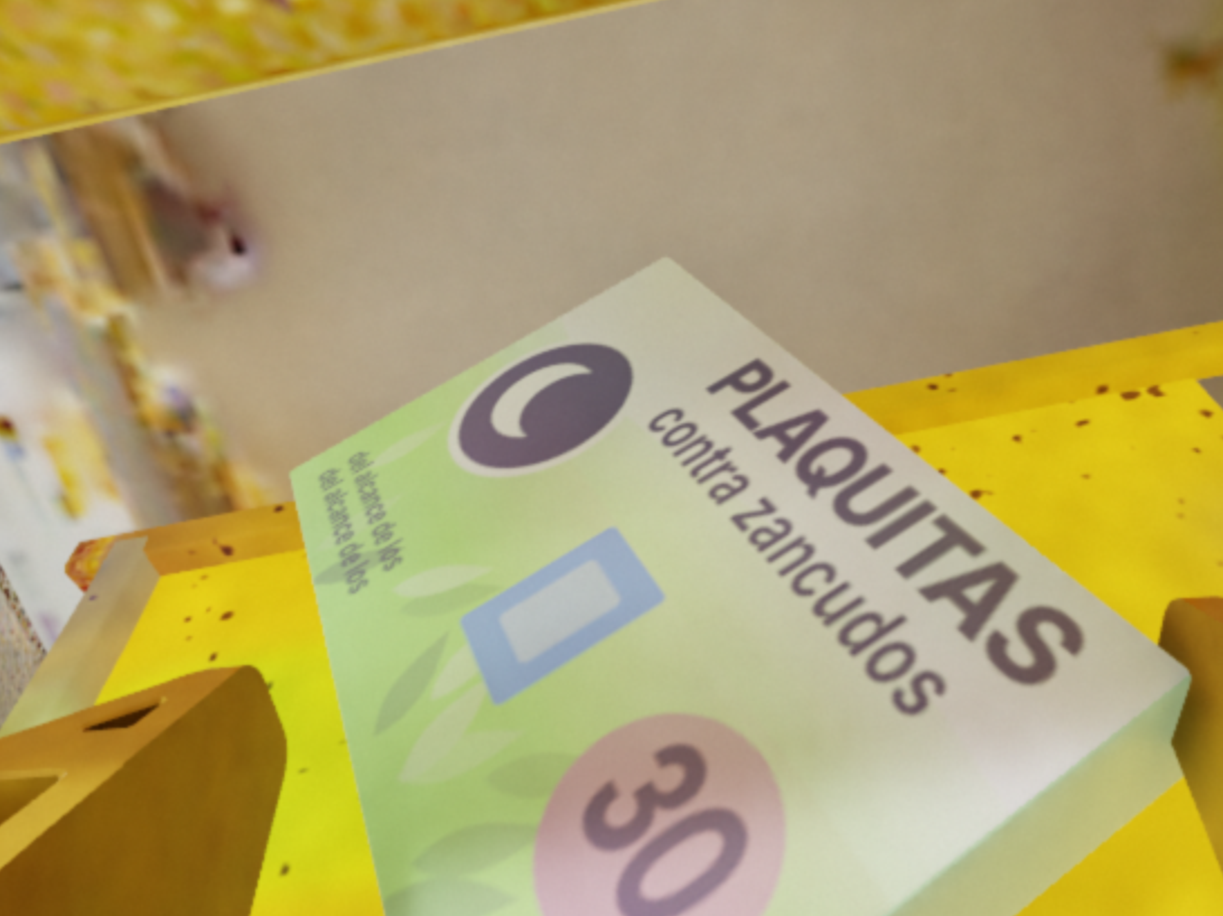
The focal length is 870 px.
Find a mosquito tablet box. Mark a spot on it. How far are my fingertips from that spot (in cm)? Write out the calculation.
Where the fingertips would meet: at (718, 660), depth: about 9.4 cm
Mosquito tablet box: at (818, 693), depth: about 9.7 cm
Forward = object depth - fingertip depth = 9.7 - 9.4 = 0.3 cm
Right of the fingertips: about 1.1 cm
Down from the fingertips: about 0.5 cm
Total distance = sqrt(forward^2 + right^2 + down^2) = sqrt(0.3^2 + 1.1^2 + 0.5^2) = 1.2 cm
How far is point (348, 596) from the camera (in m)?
0.13
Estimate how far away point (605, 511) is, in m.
0.13
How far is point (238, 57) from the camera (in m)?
0.03
